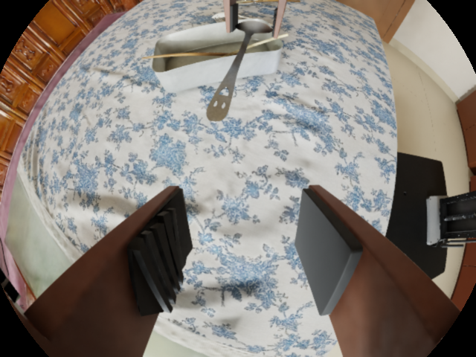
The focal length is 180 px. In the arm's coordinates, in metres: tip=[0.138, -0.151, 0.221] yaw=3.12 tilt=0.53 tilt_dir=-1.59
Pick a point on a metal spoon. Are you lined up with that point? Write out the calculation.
Metal spoon: pixel (216, 114)
Where the gripper would land: (244, 219)
Offset right in the image ≈ -0.022 m
Offset up in the image ≈ 0.083 m
Image right, in the arm's axes = (cos(yaw), sin(yaw)) = (cos(3.12), sin(3.12)) = (-1.000, 0.022)
Image up, in the arm's axes = (-sin(yaw), cos(yaw)) = (-0.022, -1.000)
Move = offset right * image right + offset up * image up = -0.022 * (-1.000, 0.022) + 0.083 * (-0.022, -1.000) = (0.020, -0.083) m
New position = tip + move = (0.138, -0.151) + (0.020, -0.083) = (0.158, -0.234) m
Length of the move = sqrt(0.020^2 + (-0.083)^2) = 0.085 m
Lined up (within 0.02 m)? 0.085 >= 0.02, so no
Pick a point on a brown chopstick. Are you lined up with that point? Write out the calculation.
Brown chopstick: pixel (193, 53)
Where the gripper would land: (244, 219)
Offset right in the image ≈ -0.081 m
Offset up in the image ≈ 0.262 m
Image right, in the arm's axes = (cos(yaw), sin(yaw)) = (cos(3.12), sin(3.12)) = (-1.000, 0.022)
Image up, in the arm's axes = (-sin(yaw), cos(yaw)) = (-0.022, -1.000)
Move = offset right * image right + offset up * image up = -0.081 * (-1.000, 0.022) + 0.262 * (-0.022, -1.000) = (0.075, -0.264) m
New position = tip + move = (0.138, -0.151) + (0.075, -0.264) = (0.213, -0.415) m
Length of the move = sqrt(0.075^2 + (-0.264)^2) = 0.274 m
Lined up (within 0.02 m)? 0.274 >= 0.02, so no
